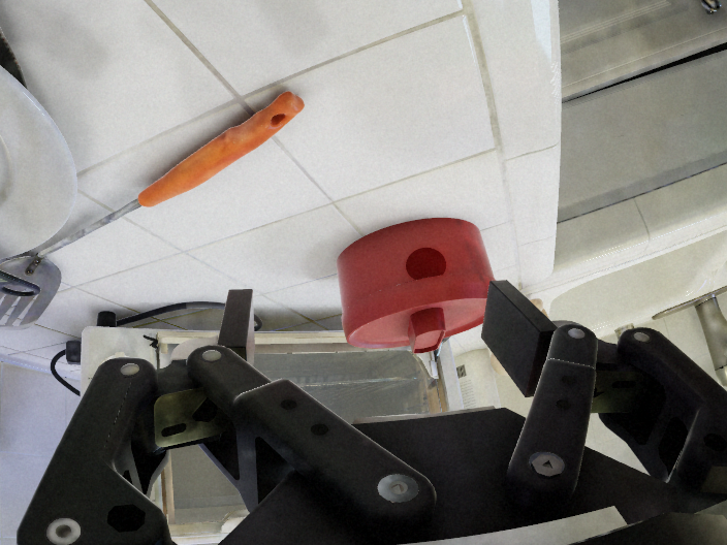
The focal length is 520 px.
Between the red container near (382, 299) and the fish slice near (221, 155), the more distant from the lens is the red container.
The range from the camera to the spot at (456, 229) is 35 centimeters.
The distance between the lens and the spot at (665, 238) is 52 centimeters.
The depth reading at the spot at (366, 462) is 8 centimeters.
